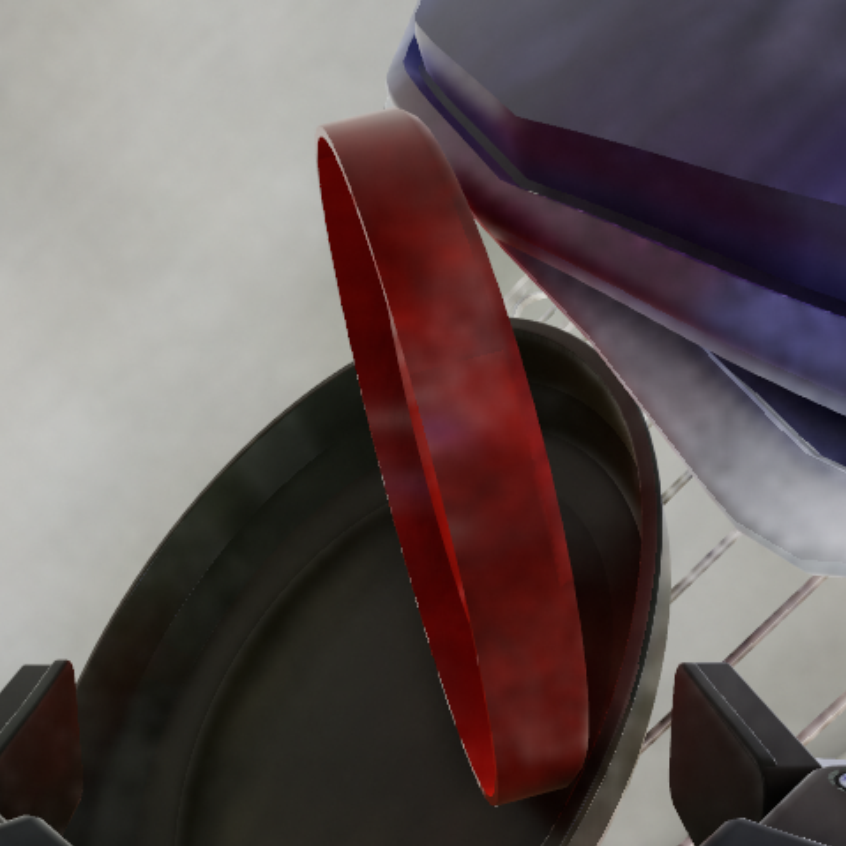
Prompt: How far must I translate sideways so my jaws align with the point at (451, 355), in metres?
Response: Maybe 0.013 m right.

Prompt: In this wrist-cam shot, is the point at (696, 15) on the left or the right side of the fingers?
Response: The answer is right.

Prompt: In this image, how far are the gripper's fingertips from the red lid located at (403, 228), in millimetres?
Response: Something like 82 mm.

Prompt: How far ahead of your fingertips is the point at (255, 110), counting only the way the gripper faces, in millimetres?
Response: Approximately 420 mm.

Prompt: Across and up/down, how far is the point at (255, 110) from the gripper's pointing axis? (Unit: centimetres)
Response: It's 5.6 cm left and 13.6 cm up in the gripper's frame.

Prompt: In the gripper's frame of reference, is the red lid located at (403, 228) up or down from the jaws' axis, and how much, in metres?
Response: The gripper should go 0.071 m up.

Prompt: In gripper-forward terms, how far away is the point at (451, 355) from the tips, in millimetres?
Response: 27 mm in the pointing direction.

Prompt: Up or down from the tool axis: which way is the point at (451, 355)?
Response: It's up.

